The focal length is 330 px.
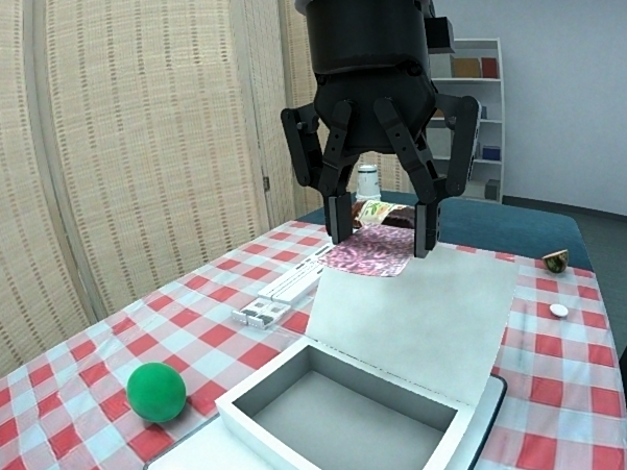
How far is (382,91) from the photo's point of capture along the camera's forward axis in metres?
0.182

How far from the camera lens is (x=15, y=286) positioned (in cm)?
42.9

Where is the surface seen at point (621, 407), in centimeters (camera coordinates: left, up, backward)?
(-32.9, -17.1, -19.7)

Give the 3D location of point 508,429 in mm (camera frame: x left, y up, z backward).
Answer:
(-183, -175, -225)

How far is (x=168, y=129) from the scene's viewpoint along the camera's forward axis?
653mm

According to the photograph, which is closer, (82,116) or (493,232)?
(82,116)

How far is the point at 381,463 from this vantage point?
21.2 cm

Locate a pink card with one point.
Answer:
(390, 255)

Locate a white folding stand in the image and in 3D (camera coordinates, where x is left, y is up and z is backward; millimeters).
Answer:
[258, 311], at (79, -109, -453)

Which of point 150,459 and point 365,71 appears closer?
point 365,71

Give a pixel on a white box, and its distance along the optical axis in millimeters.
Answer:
(343,450), 228 millimeters

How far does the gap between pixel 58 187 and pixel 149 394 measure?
560mm

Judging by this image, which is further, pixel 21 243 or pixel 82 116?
pixel 82 116

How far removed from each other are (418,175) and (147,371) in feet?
0.933

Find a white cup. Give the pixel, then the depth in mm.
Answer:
[364,192], 919 mm

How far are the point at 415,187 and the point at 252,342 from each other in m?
0.298

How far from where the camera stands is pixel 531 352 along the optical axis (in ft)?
1.022

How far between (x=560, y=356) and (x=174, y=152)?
79.0 centimetres

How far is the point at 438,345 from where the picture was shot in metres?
0.245

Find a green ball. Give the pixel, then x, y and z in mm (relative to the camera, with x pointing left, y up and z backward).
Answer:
(145, 395), at (154, -145, -245)

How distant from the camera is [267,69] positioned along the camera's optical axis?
887mm

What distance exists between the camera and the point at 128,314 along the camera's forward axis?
1.563 ft
